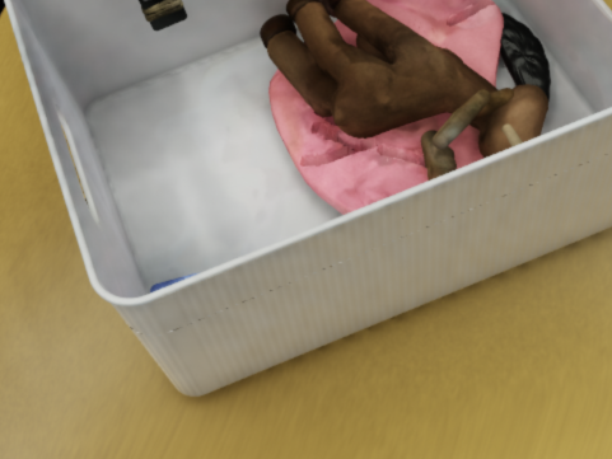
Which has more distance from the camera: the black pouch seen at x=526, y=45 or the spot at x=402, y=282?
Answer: the black pouch seen at x=526, y=45
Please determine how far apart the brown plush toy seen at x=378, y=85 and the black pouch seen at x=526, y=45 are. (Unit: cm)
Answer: 14.4 centimeters
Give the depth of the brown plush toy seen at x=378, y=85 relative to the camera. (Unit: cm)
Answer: 68.6 centimeters
